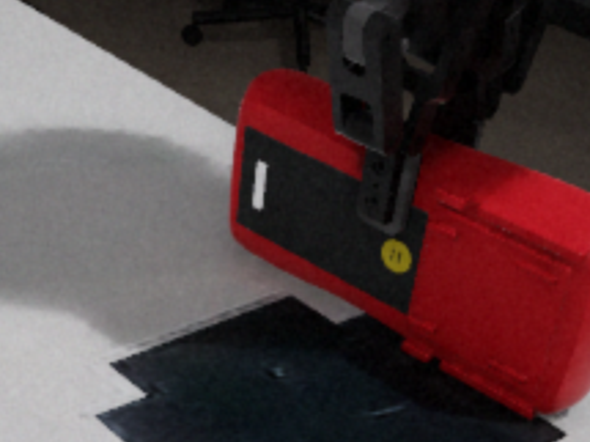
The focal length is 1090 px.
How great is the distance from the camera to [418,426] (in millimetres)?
429

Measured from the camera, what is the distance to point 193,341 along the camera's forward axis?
454 mm

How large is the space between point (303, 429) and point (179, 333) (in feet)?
0.247

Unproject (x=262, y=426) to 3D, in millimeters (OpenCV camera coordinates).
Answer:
(-13, 78, 411)

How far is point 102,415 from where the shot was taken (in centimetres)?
40.0

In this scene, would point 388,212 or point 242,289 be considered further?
point 242,289

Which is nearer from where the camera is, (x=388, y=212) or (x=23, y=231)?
(x=388, y=212)

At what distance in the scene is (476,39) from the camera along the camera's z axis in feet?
1.415

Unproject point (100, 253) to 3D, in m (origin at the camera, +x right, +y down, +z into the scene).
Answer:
(-0.090, 0.015, 0.505)

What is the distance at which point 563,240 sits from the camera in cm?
40.9

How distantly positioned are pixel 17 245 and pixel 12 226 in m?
0.018

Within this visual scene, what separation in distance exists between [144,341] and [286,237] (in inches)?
3.56

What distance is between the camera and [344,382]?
447mm

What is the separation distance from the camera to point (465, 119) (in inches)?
18.50

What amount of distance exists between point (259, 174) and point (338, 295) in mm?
66

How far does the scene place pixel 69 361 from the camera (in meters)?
0.427
